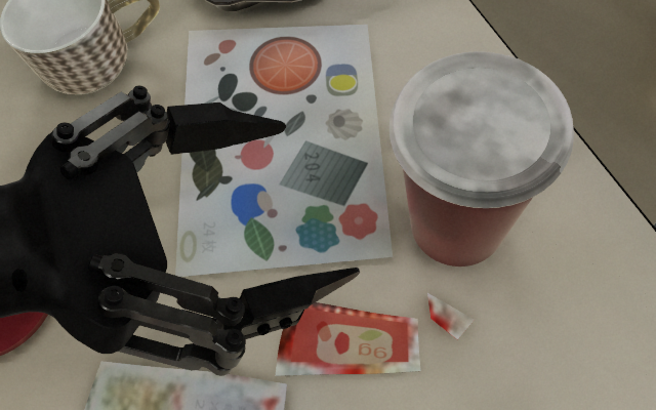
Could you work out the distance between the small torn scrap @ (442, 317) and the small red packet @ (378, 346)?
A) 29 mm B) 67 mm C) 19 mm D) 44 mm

D) 44 mm

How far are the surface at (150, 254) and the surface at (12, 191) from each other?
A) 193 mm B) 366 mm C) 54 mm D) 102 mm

C) 54 mm

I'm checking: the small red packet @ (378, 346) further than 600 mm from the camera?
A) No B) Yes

A) No

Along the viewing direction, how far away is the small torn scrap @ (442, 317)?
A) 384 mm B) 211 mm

A) 384 mm

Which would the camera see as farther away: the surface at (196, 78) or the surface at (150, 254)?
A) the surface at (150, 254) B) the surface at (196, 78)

B) the surface at (196, 78)

